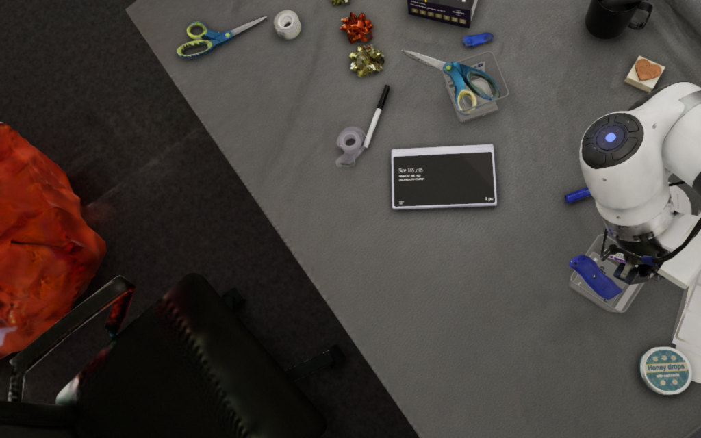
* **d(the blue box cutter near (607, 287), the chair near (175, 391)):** 95.2 cm.
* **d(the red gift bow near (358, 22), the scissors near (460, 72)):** 25.6 cm.
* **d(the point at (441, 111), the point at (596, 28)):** 32.7 cm.
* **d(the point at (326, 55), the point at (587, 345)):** 75.8 cm.
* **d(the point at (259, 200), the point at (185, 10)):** 49.1 cm.
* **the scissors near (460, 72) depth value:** 112.0 cm.
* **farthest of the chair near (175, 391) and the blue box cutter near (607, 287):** The chair.
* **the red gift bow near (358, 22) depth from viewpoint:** 123.5 cm.
